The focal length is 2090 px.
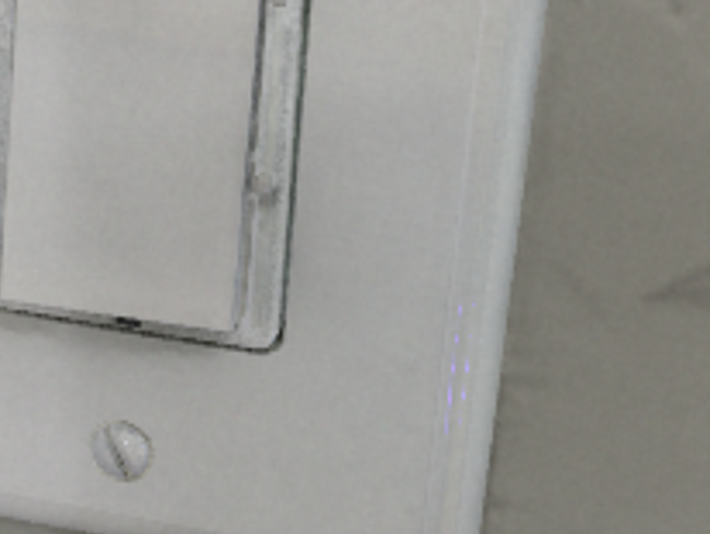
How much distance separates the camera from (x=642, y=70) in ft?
0.70

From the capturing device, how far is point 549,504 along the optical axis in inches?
9.15

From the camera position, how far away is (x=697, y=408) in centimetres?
22.5

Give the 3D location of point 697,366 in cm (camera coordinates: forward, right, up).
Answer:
(22.4, 3.6, -1.1)

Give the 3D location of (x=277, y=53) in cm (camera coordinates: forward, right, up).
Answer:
(21.1, -0.8, 2.2)

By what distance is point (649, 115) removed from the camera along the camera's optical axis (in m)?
0.21

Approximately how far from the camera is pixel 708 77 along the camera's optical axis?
0.21 meters

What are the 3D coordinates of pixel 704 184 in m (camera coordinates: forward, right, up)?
(0.216, 0.035, 0.008)

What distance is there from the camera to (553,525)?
233 mm

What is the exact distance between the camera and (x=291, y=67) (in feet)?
0.69

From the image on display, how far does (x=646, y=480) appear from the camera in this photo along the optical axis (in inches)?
9.03

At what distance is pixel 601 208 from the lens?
21.9 centimetres
